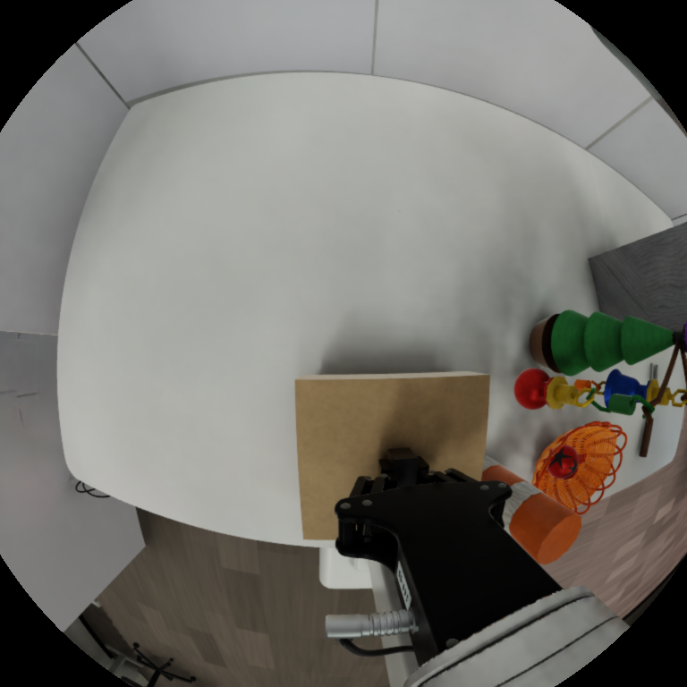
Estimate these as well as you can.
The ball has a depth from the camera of 20.1 centimeters.
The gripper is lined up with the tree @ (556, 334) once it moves 15.8 centimeters right and 9.7 centimeters up.
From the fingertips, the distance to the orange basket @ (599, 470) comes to 32.5 centimeters.
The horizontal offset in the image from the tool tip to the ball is 13.0 centimeters right.
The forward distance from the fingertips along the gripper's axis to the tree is 1.8 centimeters.
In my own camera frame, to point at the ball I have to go up.
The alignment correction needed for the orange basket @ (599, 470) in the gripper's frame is 31.1 centimeters right and 8.4 centimeters down.
